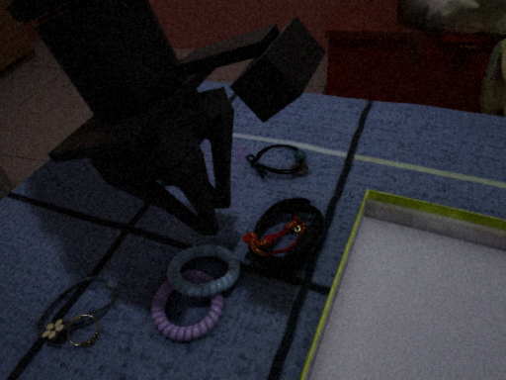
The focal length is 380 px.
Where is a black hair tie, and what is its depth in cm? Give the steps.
Pixel: (300, 158)
Opposite edges: (250, 163), (306, 157)
Size in the image = √((306 − 250)² + (163 − 157)²) = 56 px
Physical size ≈ 5.8 cm
Depth = focal length × physical size ÷ size in the image = 380 × 5.8 ÷ 56 = 39.4 cm
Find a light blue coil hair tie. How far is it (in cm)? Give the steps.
Pixel: (232, 273)
Opposite edges: (168, 276), (240, 264)
Size in the image = √((240 − 168)² + (276 − 264)²) = 73 px
Physical size ≈ 5.5 cm
Depth = focal length × physical size ÷ size in the image = 380 × 5.5 ÷ 73 = 28.6 cm
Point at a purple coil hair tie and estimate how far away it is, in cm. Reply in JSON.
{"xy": [181, 332], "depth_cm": 26.2}
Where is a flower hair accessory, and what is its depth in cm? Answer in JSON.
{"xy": [49, 333], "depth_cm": 26.4}
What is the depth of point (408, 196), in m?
0.346
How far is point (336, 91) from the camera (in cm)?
121.7
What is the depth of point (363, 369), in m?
0.240
